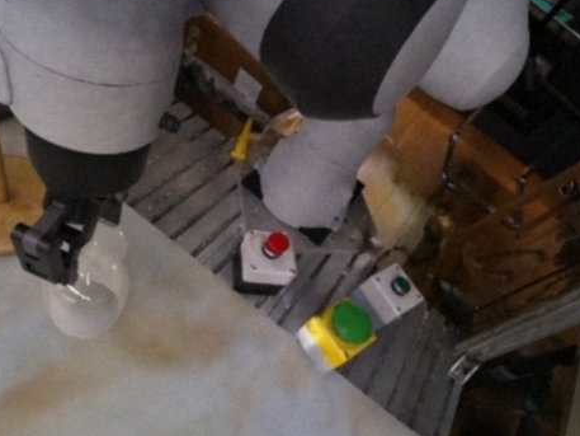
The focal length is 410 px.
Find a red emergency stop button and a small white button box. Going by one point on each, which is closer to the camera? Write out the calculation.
Red emergency stop button: pixel (260, 259), depth ≈ 55.6 cm
Small white button box: pixel (390, 285), depth ≈ 61.5 cm
Compare the depths: 55.6 < 61.5
Closer: red emergency stop button
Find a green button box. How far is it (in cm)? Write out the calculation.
Pixel: (325, 348)
Opposite edges: (307, 353), (367, 314)
Size in the image = sqrt((367 - 307)^2 + (353 - 314)^2) = 72 px
Real size ≈ 10.3 cm
Distance from the camera = focal length * real size / size in the image = 410 * 10.3 / 72 = 58.7 cm
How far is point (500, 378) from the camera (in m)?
1.198
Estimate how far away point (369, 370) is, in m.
0.609
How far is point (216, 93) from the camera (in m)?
1.184
